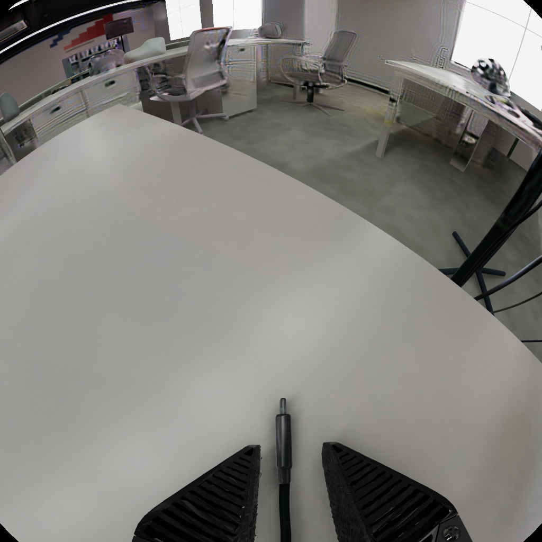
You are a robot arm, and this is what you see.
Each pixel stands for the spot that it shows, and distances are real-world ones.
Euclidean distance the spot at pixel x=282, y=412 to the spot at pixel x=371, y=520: 6.5 cm
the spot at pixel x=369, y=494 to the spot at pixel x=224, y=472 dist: 4.3 cm
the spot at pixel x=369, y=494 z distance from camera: 4.7 cm
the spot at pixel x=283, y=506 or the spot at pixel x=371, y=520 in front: the spot at pixel x=371, y=520
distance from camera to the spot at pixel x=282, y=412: 9.9 cm
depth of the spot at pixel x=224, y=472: 6.1 cm
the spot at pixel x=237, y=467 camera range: 6.3 cm
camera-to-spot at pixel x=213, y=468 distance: 6.1 cm
